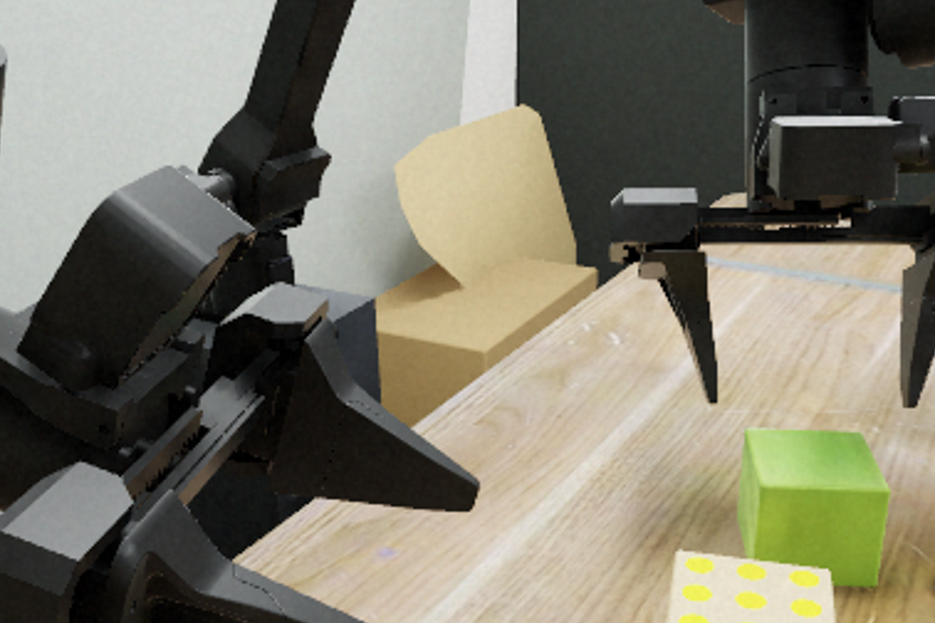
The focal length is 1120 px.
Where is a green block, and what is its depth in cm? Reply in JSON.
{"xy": [842, 498], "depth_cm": 48.7}
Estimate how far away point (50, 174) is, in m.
1.42
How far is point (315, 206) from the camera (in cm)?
190.4
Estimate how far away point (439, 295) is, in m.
2.10
